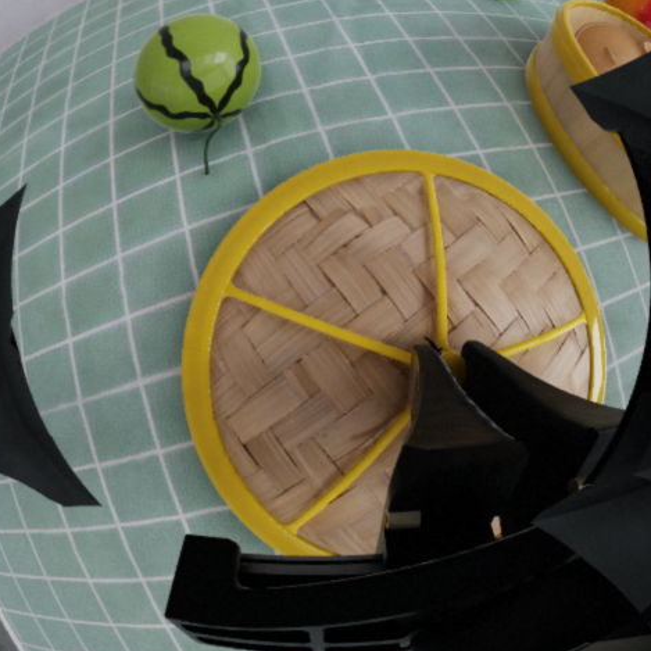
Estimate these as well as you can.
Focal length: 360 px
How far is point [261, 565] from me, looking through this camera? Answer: Estimated at 60 mm.
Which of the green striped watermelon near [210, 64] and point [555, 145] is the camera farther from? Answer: Point [555, 145] is the farther one.
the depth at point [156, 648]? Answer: It's roughly 158 mm from the lens.
